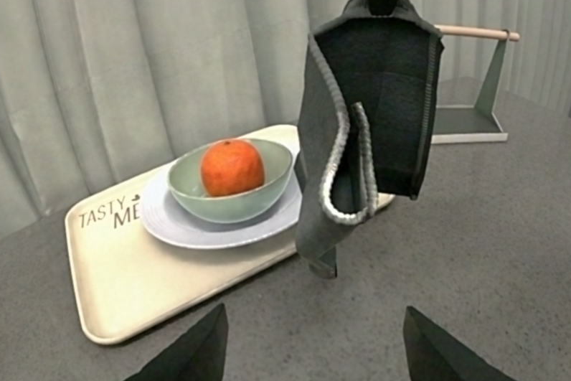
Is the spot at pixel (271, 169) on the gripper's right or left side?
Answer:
left
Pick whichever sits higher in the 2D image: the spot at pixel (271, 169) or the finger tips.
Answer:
the spot at pixel (271, 169)
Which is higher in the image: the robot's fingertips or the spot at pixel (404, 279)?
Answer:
the spot at pixel (404, 279)
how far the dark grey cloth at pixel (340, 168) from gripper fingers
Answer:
81 mm
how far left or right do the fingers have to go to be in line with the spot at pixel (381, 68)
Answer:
right: 35 mm
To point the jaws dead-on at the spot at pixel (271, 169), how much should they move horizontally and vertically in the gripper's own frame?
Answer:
left: 55 mm, then down: 52 mm
